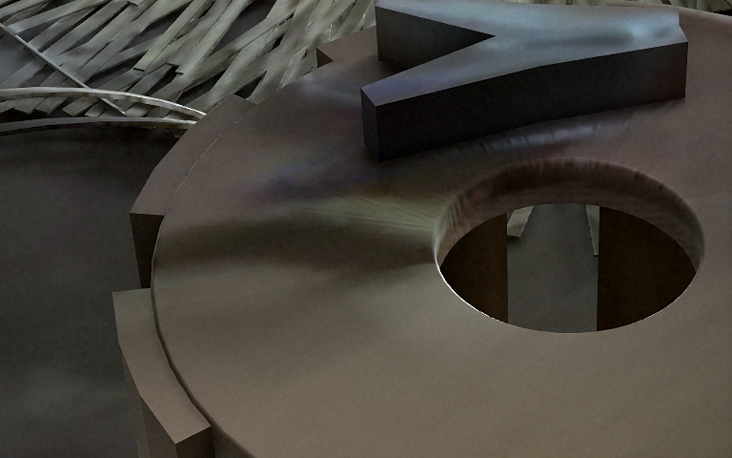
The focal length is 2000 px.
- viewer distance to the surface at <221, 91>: 75.8 cm.
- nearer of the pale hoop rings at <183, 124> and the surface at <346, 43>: The surface at <346, 43>.
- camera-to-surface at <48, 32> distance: 80.2 cm.
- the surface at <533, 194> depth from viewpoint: 45.0 cm.
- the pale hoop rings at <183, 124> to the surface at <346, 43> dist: 25.8 cm.
